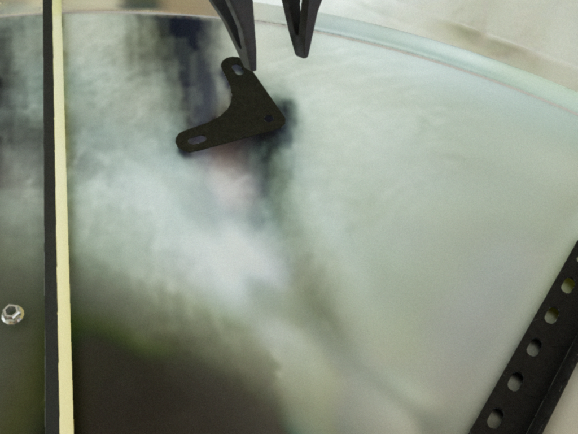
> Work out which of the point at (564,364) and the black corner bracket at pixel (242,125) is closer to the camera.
The nearer one is the point at (564,364).
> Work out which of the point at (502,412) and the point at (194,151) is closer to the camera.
The nearer one is the point at (502,412).
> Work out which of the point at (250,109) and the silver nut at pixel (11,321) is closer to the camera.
The nearer one is the silver nut at pixel (11,321).
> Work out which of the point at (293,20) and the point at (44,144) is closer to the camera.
The nearer one is the point at (44,144).
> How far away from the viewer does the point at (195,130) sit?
The depth is 443 millimetres.
